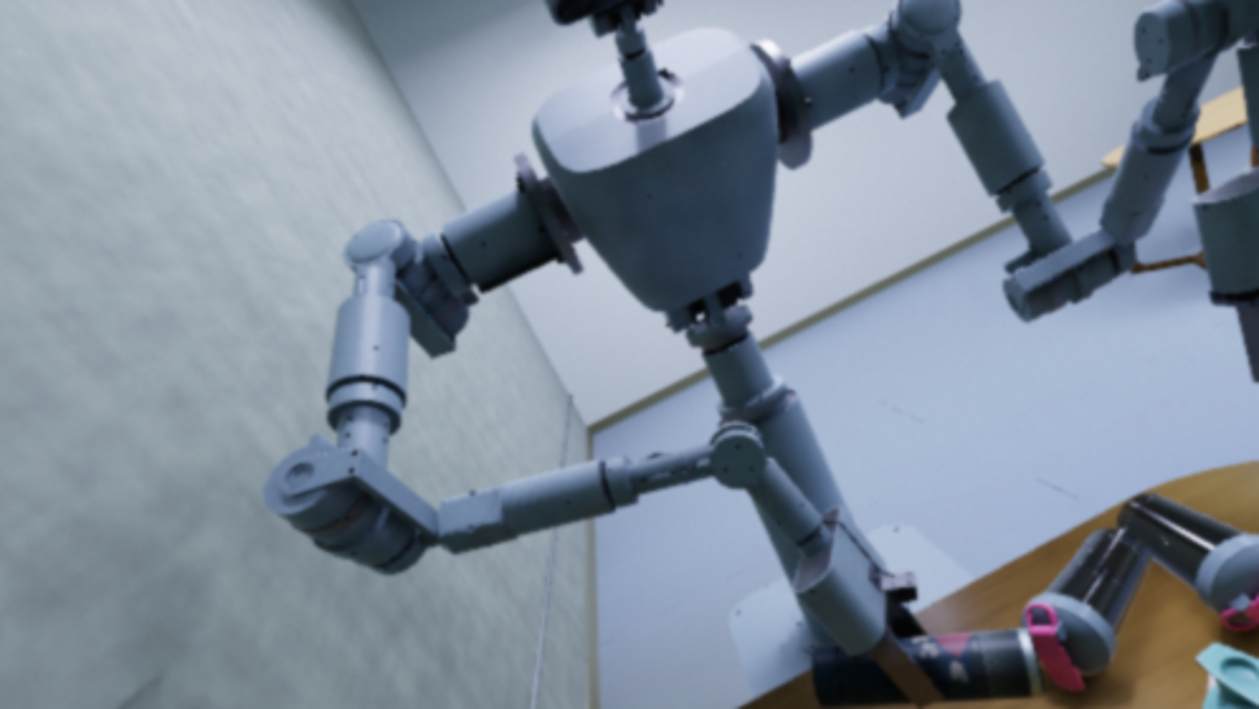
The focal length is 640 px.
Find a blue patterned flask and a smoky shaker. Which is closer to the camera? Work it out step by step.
Blue patterned flask: at (991, 662), depth ≈ 62.2 cm
Smoky shaker: at (1161, 527), depth ≈ 74.8 cm
Comparison: 62.2 < 74.8
Closer to the camera: blue patterned flask
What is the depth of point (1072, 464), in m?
2.058
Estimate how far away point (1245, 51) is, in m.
0.503
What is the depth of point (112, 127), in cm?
106.2
